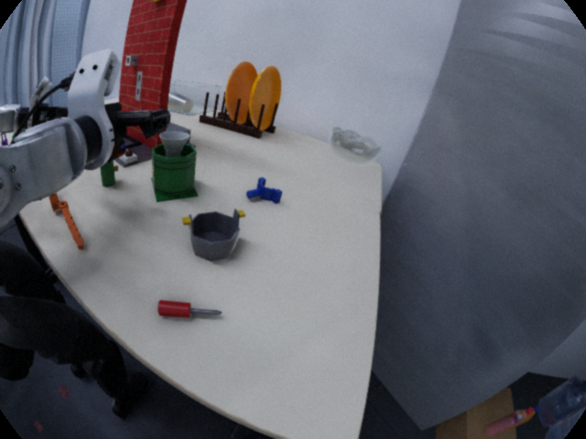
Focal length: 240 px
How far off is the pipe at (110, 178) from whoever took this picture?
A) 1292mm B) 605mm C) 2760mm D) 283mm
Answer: D)
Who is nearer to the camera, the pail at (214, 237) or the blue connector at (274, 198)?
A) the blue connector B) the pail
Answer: B)
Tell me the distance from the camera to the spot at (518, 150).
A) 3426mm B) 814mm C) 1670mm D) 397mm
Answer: D)
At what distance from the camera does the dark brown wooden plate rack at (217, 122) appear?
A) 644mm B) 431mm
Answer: A)
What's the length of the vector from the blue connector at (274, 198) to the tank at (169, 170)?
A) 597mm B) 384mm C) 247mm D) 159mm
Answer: D)
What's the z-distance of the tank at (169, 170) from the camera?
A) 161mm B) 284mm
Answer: B)
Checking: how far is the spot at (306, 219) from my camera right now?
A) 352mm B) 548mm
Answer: A)
